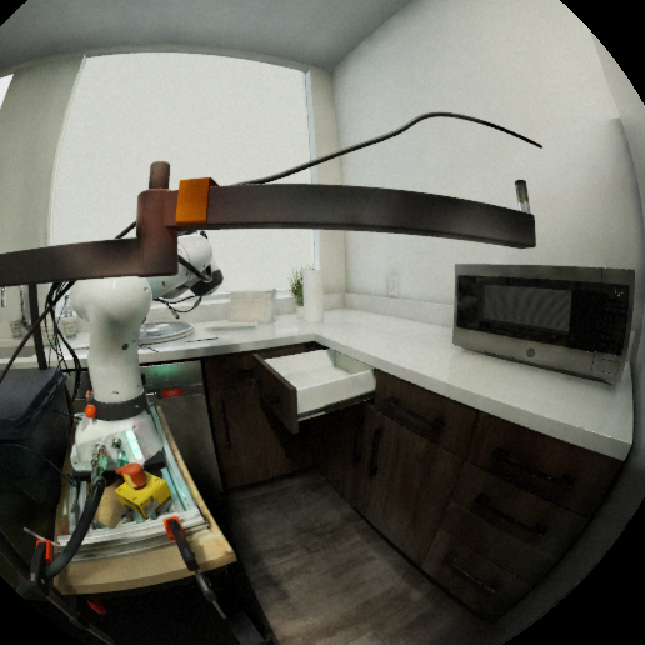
Query: If I'm looking through this camera, how far away is the cabinet door @ [418, 495], in centimeters?
Result: ~75.7 cm
Query: If I'm looking through this camera, how far away is the open drawer @ [326, 389], in centimeters?
Result: ~86.2 cm
Query: If I'm looking through this camera, how far away is the microwave @ [593, 325], in centimeters?
Result: ~48.0 cm
Query: If I'm looking through this camera, how far away is the point at [266, 581], in centimeters?
Result: ~74.0 cm
Query: If I'm looking through this camera, how far away is the point at [518, 410], in centimeters?
Result: ~48.0 cm
Query: If I'm looking through this camera, how far away is the point at [340, 413], in centimeters?
Result: ~113.8 cm
Query: Depth to the point at [314, 510], please. (Unit: centimeters)
Result: ~117.2 cm
